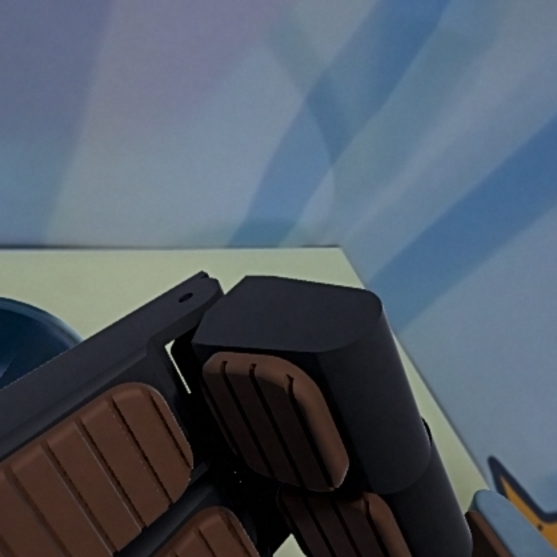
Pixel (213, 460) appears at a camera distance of 7.1 centimetres.
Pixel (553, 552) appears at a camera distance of 12.7 centimetres.
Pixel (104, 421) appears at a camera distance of 5.2 centimetres.
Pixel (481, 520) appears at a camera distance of 13.2 centimetres.
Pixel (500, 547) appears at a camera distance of 12.5 centimetres.
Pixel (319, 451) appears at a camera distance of 4.8 centimetres.
